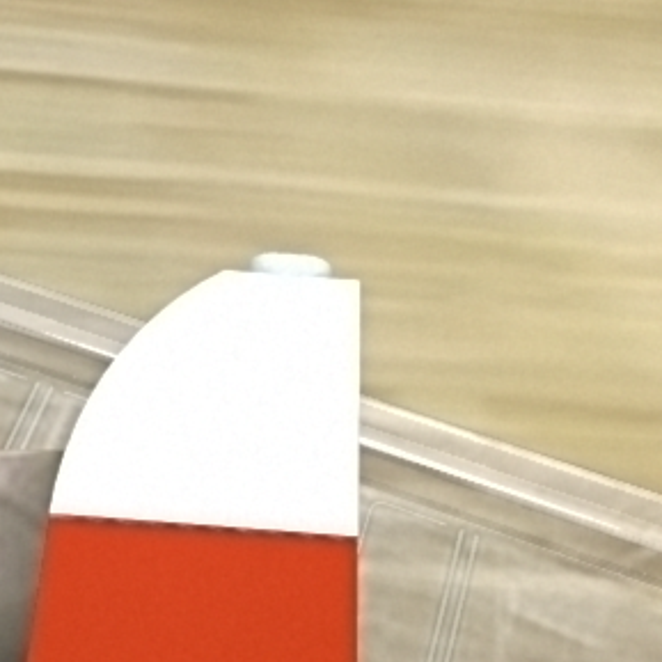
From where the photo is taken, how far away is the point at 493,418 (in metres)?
0.271

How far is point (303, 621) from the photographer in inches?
4.19

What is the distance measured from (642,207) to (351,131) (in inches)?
3.32

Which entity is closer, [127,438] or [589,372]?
[127,438]

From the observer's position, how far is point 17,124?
0.967ft

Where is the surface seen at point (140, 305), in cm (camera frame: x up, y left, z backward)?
(0.7, 4.9, -27.4)

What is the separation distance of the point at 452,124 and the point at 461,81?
0.017m

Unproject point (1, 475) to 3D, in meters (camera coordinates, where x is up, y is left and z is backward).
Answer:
(-0.020, 0.045, -0.142)

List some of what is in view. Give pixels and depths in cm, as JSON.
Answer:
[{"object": "white sail brick", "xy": [230, 413], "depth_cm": 11.5}]

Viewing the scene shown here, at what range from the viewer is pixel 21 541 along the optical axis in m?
0.138

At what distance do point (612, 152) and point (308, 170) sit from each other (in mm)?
89

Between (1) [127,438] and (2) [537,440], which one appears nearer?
(1) [127,438]

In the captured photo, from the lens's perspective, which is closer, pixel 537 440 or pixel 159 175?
pixel 537 440

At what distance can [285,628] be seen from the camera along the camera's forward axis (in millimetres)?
106

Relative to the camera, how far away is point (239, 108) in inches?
12.06

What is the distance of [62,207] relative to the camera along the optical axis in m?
0.284

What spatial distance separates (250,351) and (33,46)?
223 mm

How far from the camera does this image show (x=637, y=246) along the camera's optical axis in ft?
0.984
